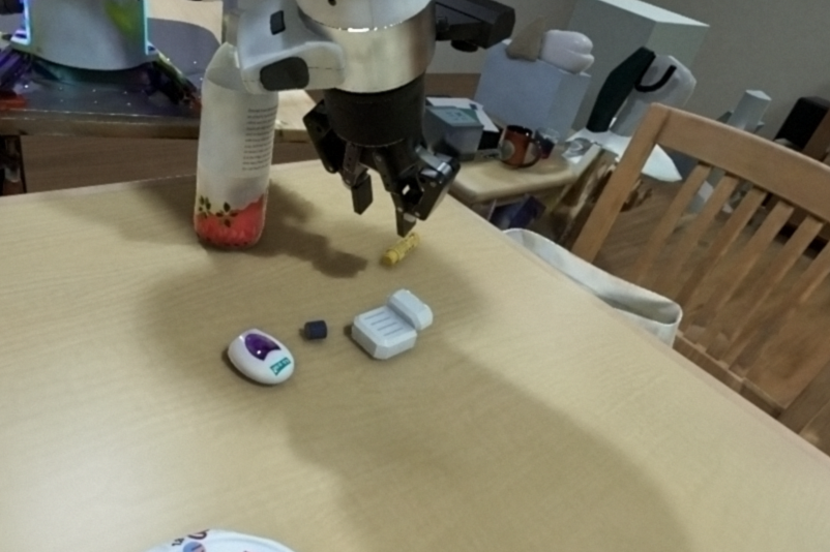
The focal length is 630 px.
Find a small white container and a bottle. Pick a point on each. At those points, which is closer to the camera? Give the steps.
Small white container: at (262, 365), depth: about 46.0 cm
Bottle: at (234, 155), depth: about 54.4 cm
Compare the depths: 46.0 < 54.4
Closer to the camera: small white container
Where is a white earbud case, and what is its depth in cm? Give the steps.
Pixel: (397, 325)
Opposite edges: (362, 345), (426, 305)
Apparent size = sqrt((426 - 362)^2 + (345 - 305)^2) = 75 px
Physical size: about 6.4 cm
Distance from the camera = focal length * physical size / apparent size = 630 * 6.4 / 75 = 53.8 cm
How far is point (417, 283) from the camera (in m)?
0.63
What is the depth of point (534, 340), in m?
0.59
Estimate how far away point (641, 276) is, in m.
1.12
